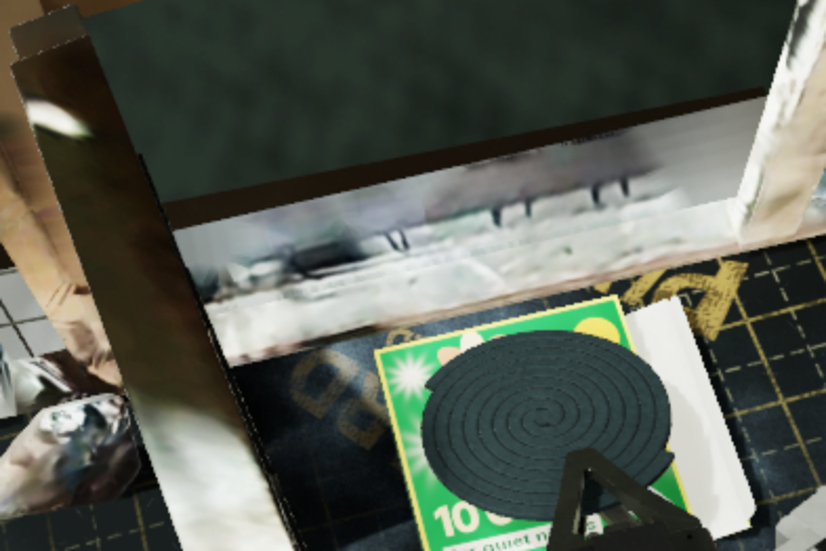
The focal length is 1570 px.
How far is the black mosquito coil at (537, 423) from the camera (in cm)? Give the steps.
Physical size ≈ 12.5 cm
Opposite edges: (427, 462), (661, 381)
Size in pixels = √((661 − 427)² + (462 − 381)²) = 248 px
Depth = focal length × physical size ÷ size in pixels = 1570 × 12.5 ÷ 248 = 79.1 cm
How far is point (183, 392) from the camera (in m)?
0.494
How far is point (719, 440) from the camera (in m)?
0.819
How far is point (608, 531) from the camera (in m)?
0.682
